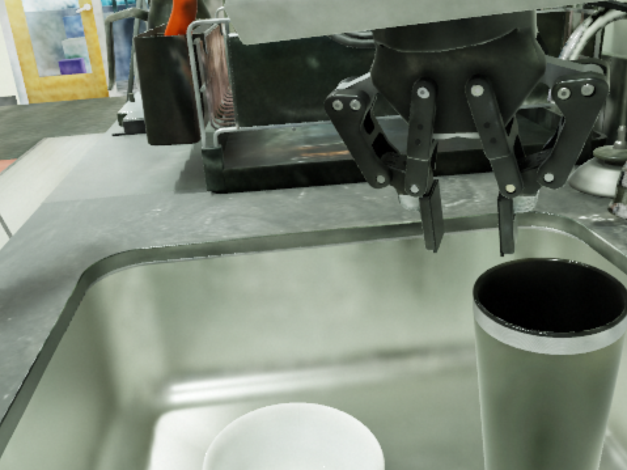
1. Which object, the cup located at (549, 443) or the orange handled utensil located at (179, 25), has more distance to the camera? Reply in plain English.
Given the cup located at (549, 443) and the orange handled utensil located at (179, 25), the farther one from the lens is the orange handled utensil.
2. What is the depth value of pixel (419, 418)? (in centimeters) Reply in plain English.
The distance from the camera to pixel (419, 418) comes out to 51.4 centimetres.
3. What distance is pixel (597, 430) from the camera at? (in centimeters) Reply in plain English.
The estimated depth of pixel (597, 430) from the camera is 37.1 centimetres.
